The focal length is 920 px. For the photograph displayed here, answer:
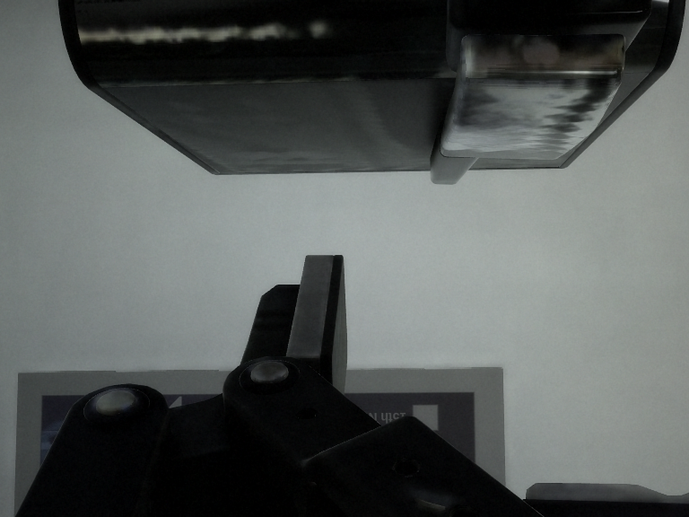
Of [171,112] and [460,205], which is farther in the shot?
[460,205]

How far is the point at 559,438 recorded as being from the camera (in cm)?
58.4

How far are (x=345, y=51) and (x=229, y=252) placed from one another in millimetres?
376

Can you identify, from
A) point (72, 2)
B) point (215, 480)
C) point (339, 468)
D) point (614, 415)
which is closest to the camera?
point (339, 468)

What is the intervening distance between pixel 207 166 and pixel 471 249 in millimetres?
242

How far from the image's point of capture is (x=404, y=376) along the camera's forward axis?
1.941 feet

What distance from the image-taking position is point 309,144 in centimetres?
35.7

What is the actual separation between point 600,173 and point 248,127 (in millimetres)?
344

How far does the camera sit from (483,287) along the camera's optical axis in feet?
1.955

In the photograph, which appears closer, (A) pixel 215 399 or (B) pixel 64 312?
(A) pixel 215 399

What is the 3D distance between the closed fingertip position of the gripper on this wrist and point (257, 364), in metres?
0.072

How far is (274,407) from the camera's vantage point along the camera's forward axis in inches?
4.35

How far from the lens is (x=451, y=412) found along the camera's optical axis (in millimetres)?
588

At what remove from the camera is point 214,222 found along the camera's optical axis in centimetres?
61.1

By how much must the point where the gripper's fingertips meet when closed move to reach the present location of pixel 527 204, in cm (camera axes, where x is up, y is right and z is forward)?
(4.0, 8.2, 43.0)

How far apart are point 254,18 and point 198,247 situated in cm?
38.2

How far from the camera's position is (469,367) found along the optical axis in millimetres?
592

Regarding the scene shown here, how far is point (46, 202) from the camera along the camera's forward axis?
2.033 feet

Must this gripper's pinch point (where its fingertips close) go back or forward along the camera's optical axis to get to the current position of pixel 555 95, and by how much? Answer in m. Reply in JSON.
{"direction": "forward", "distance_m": 0.044}

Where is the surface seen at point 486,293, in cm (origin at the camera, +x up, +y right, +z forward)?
(-2.3, 9.3, 59.6)

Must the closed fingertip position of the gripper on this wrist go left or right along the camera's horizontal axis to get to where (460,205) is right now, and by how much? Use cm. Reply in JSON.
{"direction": "right", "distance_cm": 3.8}

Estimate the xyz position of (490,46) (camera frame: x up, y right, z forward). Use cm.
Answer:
(4.8, 3.3, 20.7)

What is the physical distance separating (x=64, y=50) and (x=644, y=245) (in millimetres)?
410

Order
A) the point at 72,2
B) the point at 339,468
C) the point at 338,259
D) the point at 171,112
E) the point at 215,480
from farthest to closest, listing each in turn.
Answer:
the point at 171,112, the point at 72,2, the point at 338,259, the point at 215,480, the point at 339,468

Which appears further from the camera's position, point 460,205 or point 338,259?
point 460,205

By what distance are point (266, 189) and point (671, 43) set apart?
400 millimetres

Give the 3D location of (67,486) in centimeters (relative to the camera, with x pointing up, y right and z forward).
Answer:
(-2.4, -3.0, 9.9)
